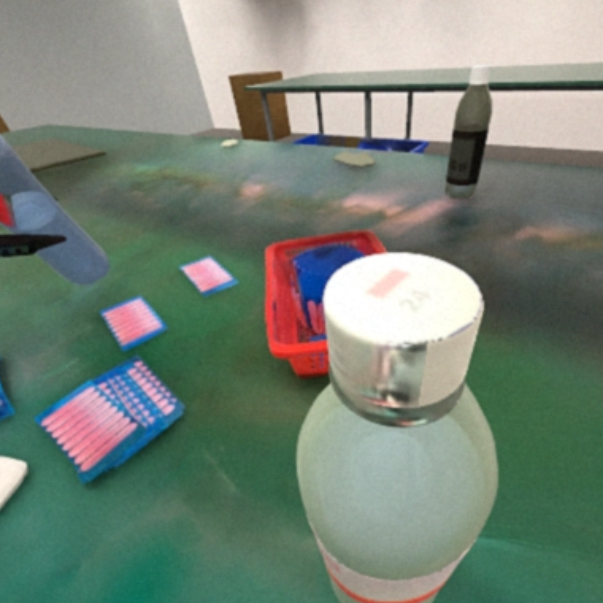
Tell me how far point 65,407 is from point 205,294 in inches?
8.43

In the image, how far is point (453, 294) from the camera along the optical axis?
2.31 inches

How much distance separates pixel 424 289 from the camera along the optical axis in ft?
0.201

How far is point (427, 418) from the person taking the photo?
62mm

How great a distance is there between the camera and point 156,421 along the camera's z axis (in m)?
0.318

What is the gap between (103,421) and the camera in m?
0.325

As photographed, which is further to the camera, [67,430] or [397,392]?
[67,430]

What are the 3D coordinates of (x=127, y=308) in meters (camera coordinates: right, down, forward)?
(-0.238, 0.015, 0.496)

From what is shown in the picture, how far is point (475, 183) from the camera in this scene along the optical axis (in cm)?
64.2

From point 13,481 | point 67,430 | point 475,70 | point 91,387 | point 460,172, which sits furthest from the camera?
point 460,172

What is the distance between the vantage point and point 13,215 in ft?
1.272

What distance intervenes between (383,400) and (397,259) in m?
0.032

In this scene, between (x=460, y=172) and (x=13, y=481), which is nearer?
(x=13, y=481)

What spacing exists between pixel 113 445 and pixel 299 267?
264mm

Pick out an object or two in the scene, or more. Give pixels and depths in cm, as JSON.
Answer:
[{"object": "clear bottle", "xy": [408, 521], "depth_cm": 6.8}]

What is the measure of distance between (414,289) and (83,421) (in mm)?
371

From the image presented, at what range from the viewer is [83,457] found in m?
0.297

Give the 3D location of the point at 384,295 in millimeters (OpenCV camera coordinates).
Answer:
(17, -1, 62)
